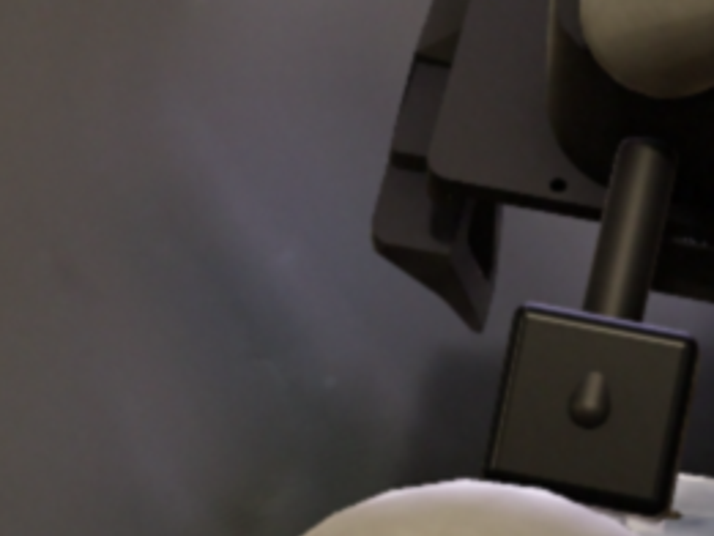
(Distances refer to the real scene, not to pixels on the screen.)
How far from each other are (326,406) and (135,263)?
0.070 metres

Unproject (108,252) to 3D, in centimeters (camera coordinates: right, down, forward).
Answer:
(-6.8, -0.4, 152.5)

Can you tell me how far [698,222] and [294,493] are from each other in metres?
0.234

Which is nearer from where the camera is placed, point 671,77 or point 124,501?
point 671,77

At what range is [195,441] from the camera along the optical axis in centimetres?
149.2

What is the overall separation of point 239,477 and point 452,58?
19.6 cm

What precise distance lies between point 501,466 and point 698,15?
111 millimetres

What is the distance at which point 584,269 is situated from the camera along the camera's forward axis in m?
1.515

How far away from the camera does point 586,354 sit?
124.2 centimetres

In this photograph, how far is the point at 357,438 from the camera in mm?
1491

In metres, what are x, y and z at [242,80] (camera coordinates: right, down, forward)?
(-0.032, -0.052, 1.552)

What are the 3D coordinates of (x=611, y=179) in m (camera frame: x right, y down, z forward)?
(0.057, -0.020, 1.264)

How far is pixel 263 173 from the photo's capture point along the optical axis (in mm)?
1536

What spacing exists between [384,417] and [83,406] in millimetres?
81

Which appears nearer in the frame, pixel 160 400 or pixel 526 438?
pixel 526 438

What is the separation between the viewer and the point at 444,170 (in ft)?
4.225

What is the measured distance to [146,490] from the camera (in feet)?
4.872

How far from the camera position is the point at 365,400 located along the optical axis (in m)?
1.497

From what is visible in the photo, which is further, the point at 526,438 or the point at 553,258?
the point at 553,258

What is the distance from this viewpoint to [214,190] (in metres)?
1.534

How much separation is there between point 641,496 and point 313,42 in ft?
1.146
